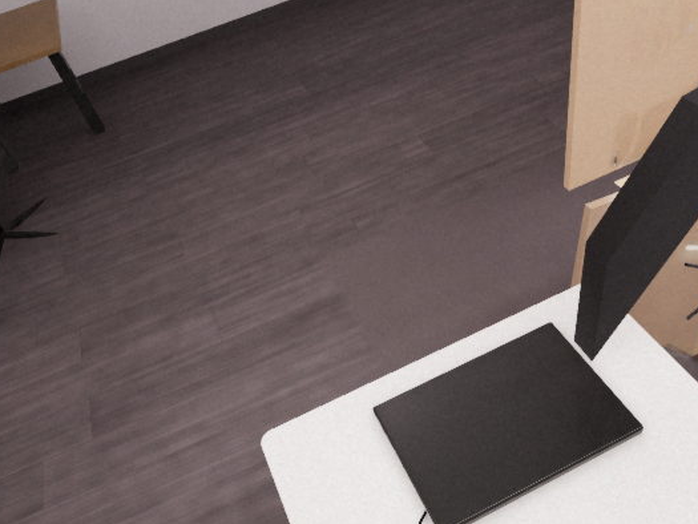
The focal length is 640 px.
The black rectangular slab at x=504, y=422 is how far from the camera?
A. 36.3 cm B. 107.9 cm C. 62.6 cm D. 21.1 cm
B. 107.9 cm
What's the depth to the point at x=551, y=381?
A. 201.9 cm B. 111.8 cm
B. 111.8 cm
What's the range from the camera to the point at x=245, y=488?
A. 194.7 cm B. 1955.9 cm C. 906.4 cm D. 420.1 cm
A. 194.7 cm
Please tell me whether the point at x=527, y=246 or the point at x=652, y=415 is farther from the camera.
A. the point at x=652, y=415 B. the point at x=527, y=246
B. the point at x=527, y=246
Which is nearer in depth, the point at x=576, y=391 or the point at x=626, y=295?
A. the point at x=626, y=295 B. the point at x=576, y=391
A. the point at x=626, y=295
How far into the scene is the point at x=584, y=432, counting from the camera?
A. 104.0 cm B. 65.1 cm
A. 104.0 cm
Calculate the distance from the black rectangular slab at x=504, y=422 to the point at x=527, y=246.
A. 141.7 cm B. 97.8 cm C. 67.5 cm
A. 141.7 cm
